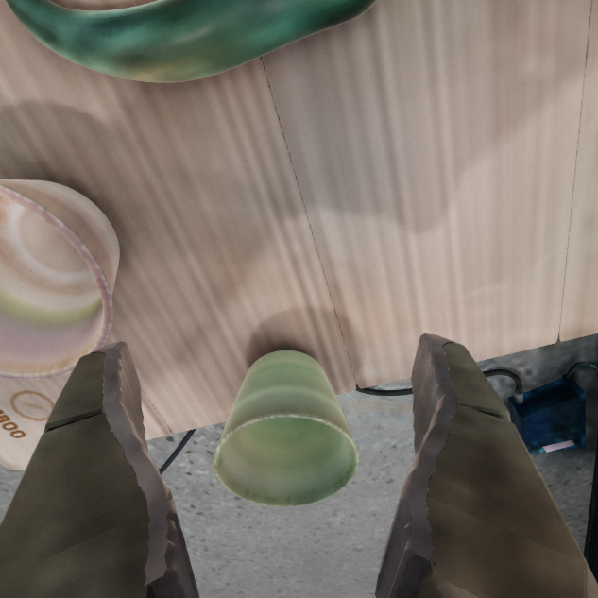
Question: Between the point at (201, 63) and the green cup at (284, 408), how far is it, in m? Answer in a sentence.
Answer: Between the green cup at (284, 408) and the point at (201, 63), the distance is 0.157 m.

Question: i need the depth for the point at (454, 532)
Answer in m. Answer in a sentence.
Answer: The camera is separated from the point at (454, 532) by 0.067 m.

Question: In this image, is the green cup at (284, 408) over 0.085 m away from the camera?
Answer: yes

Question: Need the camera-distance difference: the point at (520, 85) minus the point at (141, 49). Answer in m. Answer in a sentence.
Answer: In this image, the point at (520, 85) is behind the point at (141, 49) by roughly 0.034 m.

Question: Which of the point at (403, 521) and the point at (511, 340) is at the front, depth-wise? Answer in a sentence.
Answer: Comparing how far the point at (403, 521) and the point at (511, 340) are from the camera, the nearer is the point at (403, 521).

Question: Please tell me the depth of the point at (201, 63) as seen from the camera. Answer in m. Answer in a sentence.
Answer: The z-distance from the camera to the point at (201, 63) is 0.150 m.

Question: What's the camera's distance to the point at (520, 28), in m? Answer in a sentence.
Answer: From the viewpoint of this photo, the point at (520, 28) is 0.167 m away.

